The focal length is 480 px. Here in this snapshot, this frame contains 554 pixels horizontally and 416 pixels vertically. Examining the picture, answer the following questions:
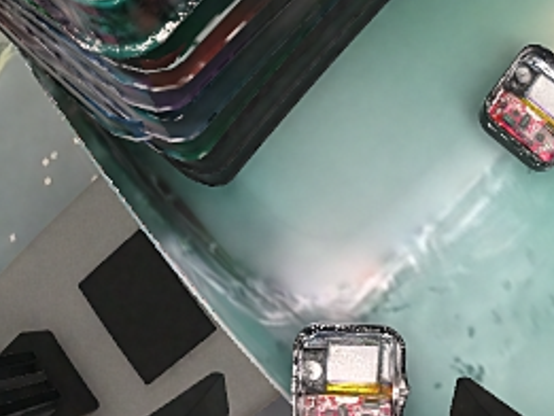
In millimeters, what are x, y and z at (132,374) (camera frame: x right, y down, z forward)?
(-231, 259, 696)

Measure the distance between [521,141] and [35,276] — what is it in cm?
79.1

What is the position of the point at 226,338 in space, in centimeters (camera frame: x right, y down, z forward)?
(-7.7, 19.3, 68.7)

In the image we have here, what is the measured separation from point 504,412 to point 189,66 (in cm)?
9.8

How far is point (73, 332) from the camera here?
2.365ft

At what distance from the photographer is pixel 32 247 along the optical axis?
759mm

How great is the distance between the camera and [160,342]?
2.269 ft

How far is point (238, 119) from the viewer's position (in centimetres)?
15.6

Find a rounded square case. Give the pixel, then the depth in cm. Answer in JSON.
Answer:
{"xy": [332, 378], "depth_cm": 15.5}

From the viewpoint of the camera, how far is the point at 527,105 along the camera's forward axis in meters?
0.16

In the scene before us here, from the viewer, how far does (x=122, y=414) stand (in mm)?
687

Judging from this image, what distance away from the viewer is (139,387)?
0.69 metres

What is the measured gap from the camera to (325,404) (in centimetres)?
15.2
